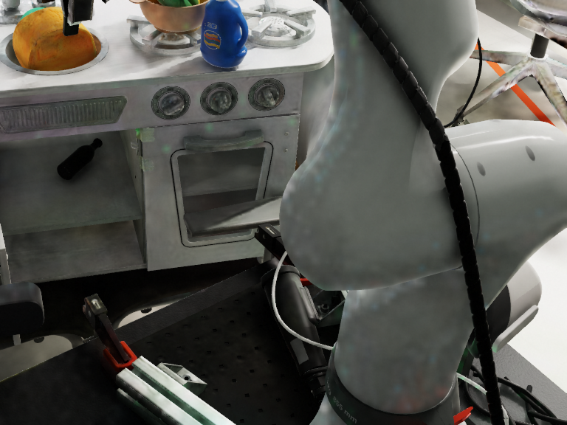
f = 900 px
As seen in the photo, which lies farther from the camera: the blue detergent bottle at (221, 50) or the black bottle at (69, 166)? Format: JSON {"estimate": "black bottle"}
Depth to the oven knob at (173, 101), please. Measure in metres. Format: JSON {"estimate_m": 1.35}
Is the camera more than 0.6 meters away from the spot at (242, 90)? Format: JSON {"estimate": true}
How much further from the lens than the spot at (162, 329) is the spot at (306, 61)? Measure in metres. Format: JSON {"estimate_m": 0.30}
Which of the spot at (424, 209) and the spot at (260, 128) is the camera farther from? Format: JSON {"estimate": "spot at (260, 128)"}
What's the distance to the spot at (166, 245) from the camera position? Measure in metres. Format: JSON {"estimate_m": 1.53}
